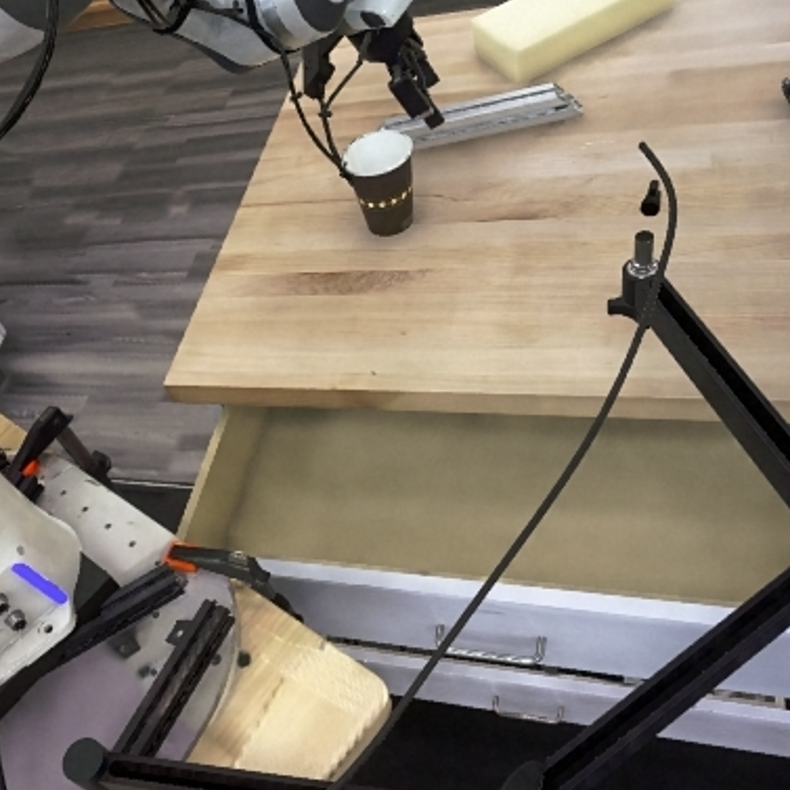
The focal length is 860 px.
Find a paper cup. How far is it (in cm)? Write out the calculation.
Position in the image: (382, 181)
Endpoints: (377, 129), (377, 234)
Size in pixels = 234 - 129 = 105 px
Real size ~ 12.8 cm
Distance from the camera = focal length * real size / size in pixels = 860 * 12.8 / 105 = 104.8 cm
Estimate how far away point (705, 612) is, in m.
0.764
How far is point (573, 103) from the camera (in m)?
1.162
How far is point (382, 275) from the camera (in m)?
1.078
